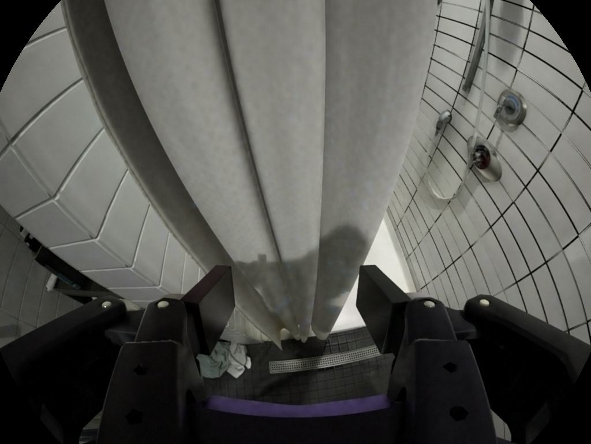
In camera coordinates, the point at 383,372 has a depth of 100 cm.
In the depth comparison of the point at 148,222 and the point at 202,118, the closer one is the point at 202,118.
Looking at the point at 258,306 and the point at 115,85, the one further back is the point at 258,306.
